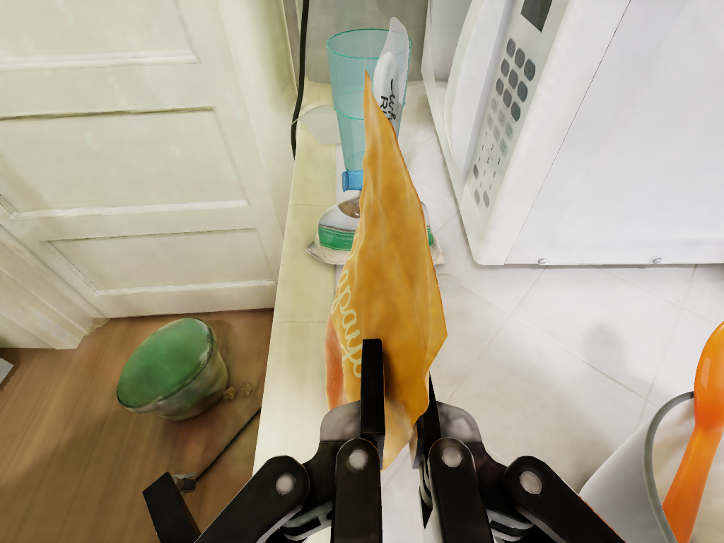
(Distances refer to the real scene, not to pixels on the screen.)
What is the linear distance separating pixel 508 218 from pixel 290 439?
227mm

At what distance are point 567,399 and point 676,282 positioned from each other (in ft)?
0.59

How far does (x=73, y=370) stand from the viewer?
1240 mm

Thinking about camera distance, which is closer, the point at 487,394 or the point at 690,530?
the point at 690,530

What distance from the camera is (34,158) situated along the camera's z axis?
835mm

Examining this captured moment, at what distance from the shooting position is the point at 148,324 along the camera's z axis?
136.1cm

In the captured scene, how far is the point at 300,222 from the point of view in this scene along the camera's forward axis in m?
0.37

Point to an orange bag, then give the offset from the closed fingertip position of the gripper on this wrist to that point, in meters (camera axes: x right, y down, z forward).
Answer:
(380, 276), offset (-0.004, -0.031, 0.000)

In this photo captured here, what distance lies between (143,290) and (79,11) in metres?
0.88

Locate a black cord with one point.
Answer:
[302, 38]

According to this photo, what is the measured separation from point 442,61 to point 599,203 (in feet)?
0.93

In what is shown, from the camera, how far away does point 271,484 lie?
3.28 inches

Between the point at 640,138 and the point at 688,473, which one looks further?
the point at 640,138

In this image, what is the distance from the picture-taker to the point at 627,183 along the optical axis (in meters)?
0.24

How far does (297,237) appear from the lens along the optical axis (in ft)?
1.15

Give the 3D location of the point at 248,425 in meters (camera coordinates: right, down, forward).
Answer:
(-0.372, 0.507, 1.109)

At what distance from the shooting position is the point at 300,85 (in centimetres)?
50.2

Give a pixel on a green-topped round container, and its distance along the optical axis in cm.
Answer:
(208, 375), 106.5 cm

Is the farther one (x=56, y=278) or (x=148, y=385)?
(x=56, y=278)

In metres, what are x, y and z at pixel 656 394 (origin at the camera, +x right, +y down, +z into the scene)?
(0.220, 0.092, 0.253)
